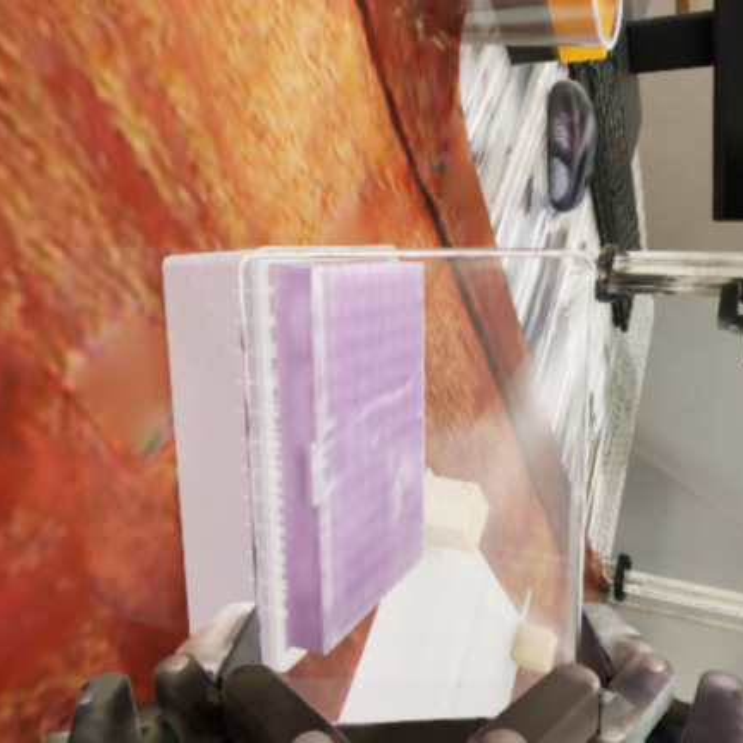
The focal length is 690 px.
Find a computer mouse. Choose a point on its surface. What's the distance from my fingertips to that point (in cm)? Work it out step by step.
Where the fingertips would meet: at (419, 598), depth: about 21.5 cm
Computer mouse: at (564, 159), depth: about 55.3 cm
Ahead = object depth - fingertip depth = 55.3 - 21.5 = 33.8 cm
Right of the fingertips: about 11.0 cm
Down from the fingertips: about -24.1 cm
Total distance = sqrt(ahead^2 + right^2 + down^2) = sqrt(33.8^2 + 11.0^2 + (-24.1)^2) = 42.9 cm
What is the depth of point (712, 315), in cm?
122.2
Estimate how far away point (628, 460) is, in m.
1.118
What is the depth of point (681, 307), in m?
1.253
